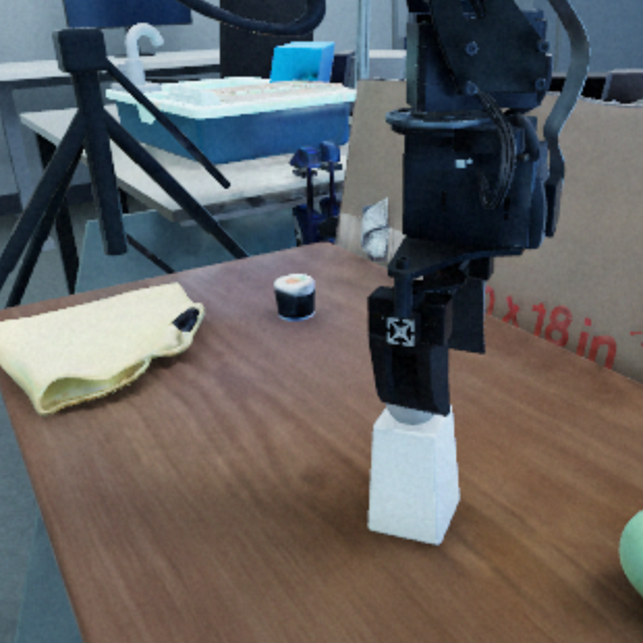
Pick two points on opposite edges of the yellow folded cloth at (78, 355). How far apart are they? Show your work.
True span ~ 13.1 cm
Edge pixels: (6, 372), (199, 327)
Span in the image = sqrt((199 - 6)**2 + (372 - 327)**2) = 198 px
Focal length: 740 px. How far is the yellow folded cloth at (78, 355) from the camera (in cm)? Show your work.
Distance from the camera = focal length * true span / span in the image = 740 * 13.1 / 198 = 49.0 cm
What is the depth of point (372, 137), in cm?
71.1
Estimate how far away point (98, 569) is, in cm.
32.6
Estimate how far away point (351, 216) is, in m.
0.745
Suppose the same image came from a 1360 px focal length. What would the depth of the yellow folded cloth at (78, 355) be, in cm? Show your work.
Distance from the camera = focal length * true span / span in the image = 1360 * 13.1 / 198 = 90.0 cm
